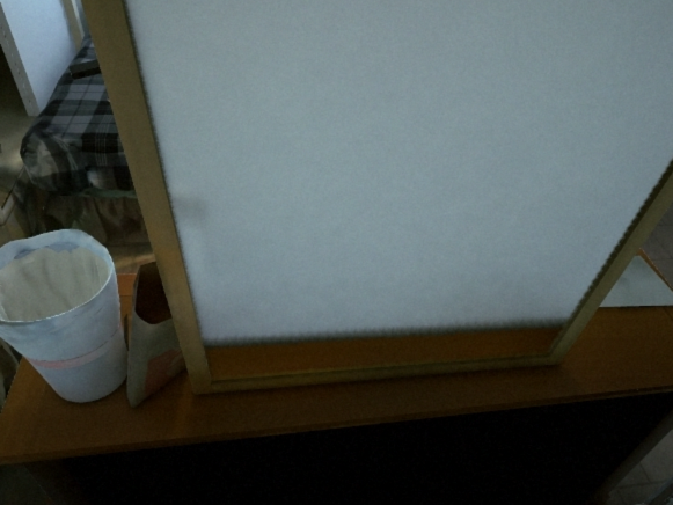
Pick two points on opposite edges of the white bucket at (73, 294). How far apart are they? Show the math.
Physical size ≈ 36.9 cm
Edge pixels: (47, 233), (72, 401)
Size in pixels = √((72 - 47)² + (401 - 233)²) = 170 px
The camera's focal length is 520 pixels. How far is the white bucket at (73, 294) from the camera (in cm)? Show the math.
Depth = focal length · physical size / size in pixels = 520 · 36.9 / 170 = 112.9 cm
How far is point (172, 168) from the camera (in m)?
0.74
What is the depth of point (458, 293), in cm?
106.8
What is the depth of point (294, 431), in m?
1.18
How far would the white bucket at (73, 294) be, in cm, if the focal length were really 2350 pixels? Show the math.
Depth = focal length · physical size / size in pixels = 2350 · 36.9 / 170 = 510.1 cm
